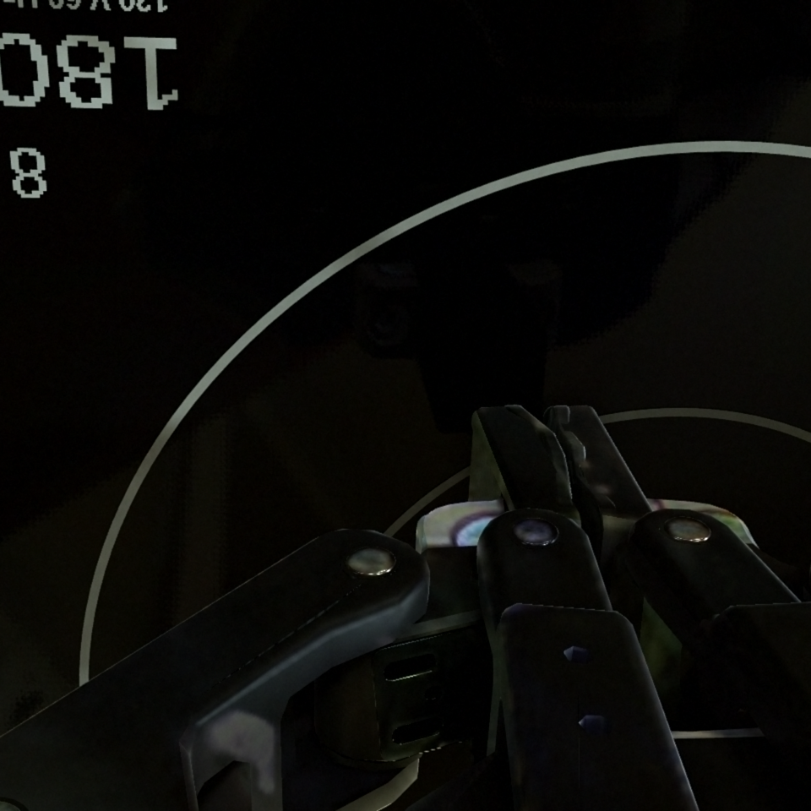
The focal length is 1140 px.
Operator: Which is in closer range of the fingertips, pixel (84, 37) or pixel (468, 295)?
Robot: Pixel (468, 295).
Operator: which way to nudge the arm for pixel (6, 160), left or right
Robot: Left.
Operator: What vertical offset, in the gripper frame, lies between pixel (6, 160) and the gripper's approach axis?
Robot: 45 mm up.
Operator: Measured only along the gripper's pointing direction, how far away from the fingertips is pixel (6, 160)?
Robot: Roughly 9 mm.
